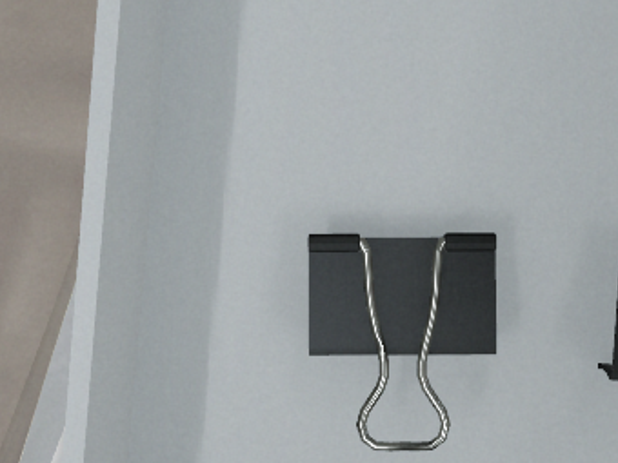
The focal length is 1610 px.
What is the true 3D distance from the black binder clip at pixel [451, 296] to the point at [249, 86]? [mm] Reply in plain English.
The point at [249, 86] lies at a distance from the black binder clip at pixel [451, 296] of about 30 millimeters.
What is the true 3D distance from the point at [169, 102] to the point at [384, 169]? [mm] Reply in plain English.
The point at [384, 169] lies at a distance from the point at [169, 102] of about 23 millimeters.
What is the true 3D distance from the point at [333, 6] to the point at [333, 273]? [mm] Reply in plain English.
The point at [333, 273] lies at a distance from the point at [333, 6] of about 27 millimeters.
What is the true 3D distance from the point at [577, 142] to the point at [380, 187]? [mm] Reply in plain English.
The point at [380, 187] lies at a distance from the point at [577, 142] of about 21 millimeters.
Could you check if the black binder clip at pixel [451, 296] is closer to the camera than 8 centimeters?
no
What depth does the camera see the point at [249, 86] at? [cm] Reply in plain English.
The distance from the camera to the point at [249, 86] is 16.4 centimeters.
